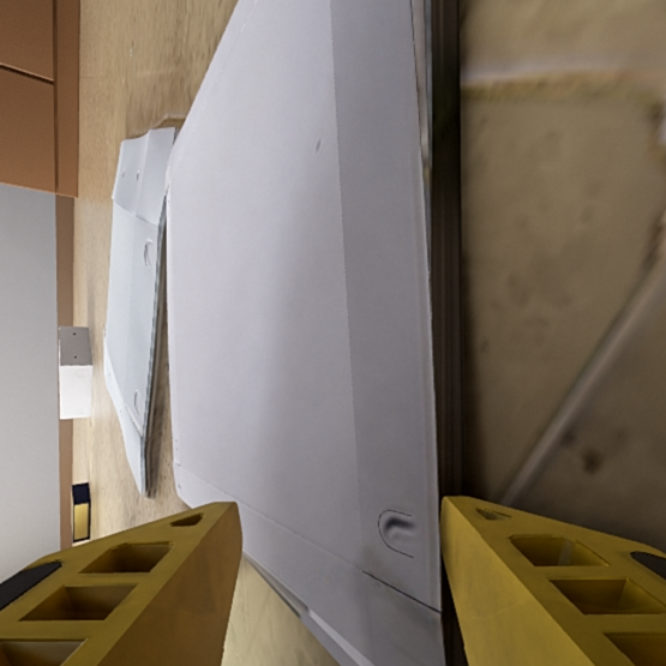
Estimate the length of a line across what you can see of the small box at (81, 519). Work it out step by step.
Actual size ≈ 18.4 cm
Edges: (81, 483), (81, 540)
Apparent size = 540 − 483 = 57 px
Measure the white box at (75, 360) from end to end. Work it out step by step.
Actual size ≈ 27.9 cm
Edges: (75, 326), (75, 417)
Apparent size = 417 − 326 = 91 px
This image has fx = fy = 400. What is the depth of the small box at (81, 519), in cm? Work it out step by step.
Distance = focal length × actual size ÷ apparent size = 400 × 18.4 ÷ 57 = 129.1 cm
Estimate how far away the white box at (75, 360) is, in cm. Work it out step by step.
Distance = focal length × actual size ÷ apparent size = 400 × 27.9 ÷ 91 = 122.6 cm
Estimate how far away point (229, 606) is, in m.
0.085
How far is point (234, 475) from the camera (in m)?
0.186
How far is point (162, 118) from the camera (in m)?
0.378
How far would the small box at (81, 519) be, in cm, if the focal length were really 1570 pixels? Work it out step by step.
Distance = focal length × actual size ÷ apparent size = 1570 × 18.4 ÷ 57 = 506.8 cm
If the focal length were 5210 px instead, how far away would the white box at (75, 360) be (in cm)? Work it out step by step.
Distance = focal length × actual size ÷ apparent size = 5210 × 27.9 ÷ 91 = 1597.4 cm
